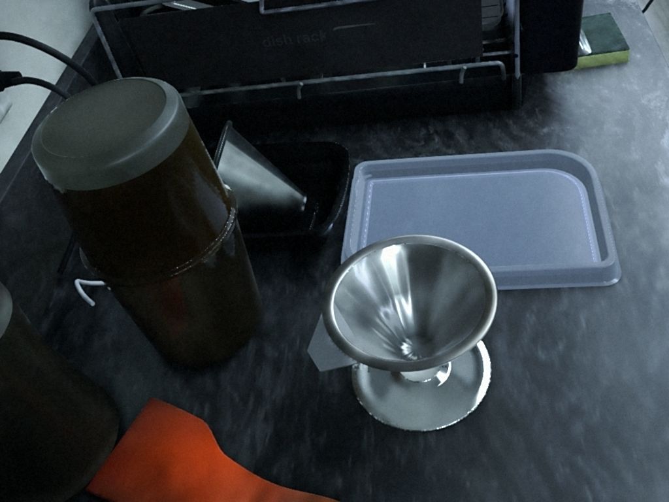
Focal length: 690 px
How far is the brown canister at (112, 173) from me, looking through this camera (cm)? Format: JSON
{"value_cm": 40.0}
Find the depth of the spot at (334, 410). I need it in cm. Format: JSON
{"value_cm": 49.3}
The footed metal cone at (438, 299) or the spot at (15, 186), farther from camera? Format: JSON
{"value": "spot at (15, 186)"}
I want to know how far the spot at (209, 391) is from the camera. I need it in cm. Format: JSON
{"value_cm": 52.5}
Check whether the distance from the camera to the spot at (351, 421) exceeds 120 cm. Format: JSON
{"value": false}
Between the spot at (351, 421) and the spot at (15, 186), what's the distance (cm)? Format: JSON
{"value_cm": 35.1}
